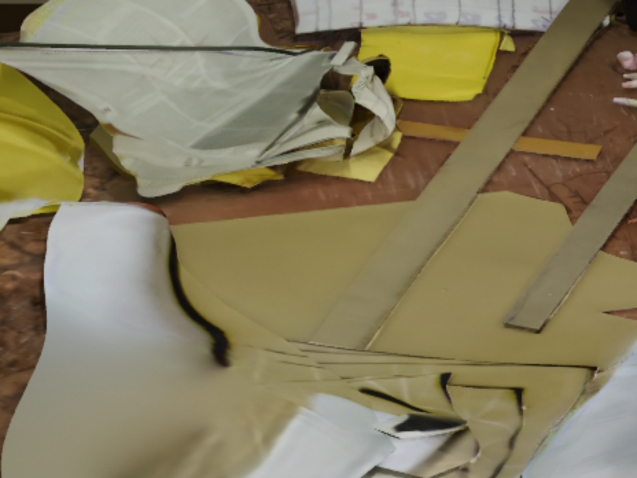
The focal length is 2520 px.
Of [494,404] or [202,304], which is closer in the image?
[494,404]

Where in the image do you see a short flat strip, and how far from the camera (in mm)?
(626, 183), 2520 mm

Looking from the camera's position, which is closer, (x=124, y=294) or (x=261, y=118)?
(x=124, y=294)

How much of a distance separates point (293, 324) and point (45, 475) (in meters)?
0.314

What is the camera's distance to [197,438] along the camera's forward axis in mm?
2165

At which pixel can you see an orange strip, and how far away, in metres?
(551, 144), 2.602 metres

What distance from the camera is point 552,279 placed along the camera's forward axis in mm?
2383

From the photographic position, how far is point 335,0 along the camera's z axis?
9.376 ft

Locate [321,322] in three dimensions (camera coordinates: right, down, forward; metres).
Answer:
(0.003, 0.078, 2.349)

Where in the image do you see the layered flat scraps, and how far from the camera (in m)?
(434, 431), 2.165 m

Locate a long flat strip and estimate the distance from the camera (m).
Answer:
[588, 8], 2.842 m

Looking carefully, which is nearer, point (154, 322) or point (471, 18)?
point (154, 322)

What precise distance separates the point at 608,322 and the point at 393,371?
21.0 cm

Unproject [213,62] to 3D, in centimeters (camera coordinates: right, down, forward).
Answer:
(-11.1, -18.7, 267.1)

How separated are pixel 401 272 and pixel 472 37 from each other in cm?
48.3

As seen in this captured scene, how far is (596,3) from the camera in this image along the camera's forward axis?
2.852 metres

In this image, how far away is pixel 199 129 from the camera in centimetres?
260.6

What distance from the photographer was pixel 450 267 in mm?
2416

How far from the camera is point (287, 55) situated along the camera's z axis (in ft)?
8.872

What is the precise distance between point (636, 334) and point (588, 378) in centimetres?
7.9

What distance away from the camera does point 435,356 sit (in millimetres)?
2293
